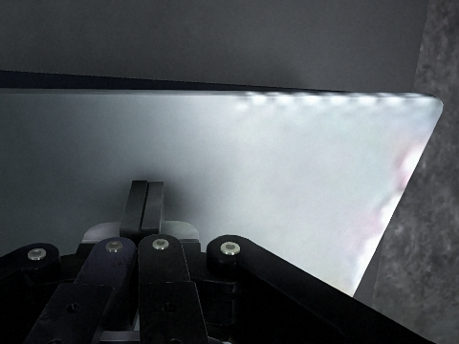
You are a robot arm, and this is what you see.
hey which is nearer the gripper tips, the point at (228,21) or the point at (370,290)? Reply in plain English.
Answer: The closer one is the point at (228,21).
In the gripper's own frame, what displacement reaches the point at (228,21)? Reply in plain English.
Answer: Move 5.9 centimetres to the right, 6.8 centimetres up and 24.7 centimetres forward.
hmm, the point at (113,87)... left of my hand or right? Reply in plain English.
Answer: For the point at (113,87), it's left.
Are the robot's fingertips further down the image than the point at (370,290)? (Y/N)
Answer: N.
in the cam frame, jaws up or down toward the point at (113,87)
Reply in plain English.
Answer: Up.
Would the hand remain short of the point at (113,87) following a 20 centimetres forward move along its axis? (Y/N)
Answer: N.
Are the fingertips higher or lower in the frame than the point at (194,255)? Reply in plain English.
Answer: In the frame, the fingertips appear higher than the point at (194,255).
